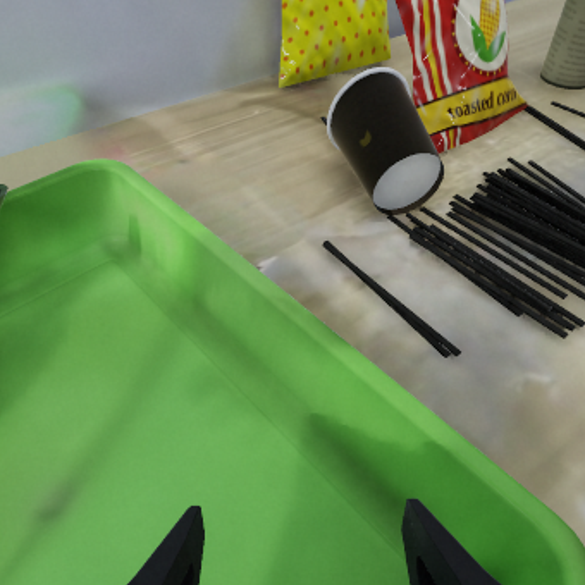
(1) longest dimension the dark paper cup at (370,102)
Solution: about 10.7 centimeters
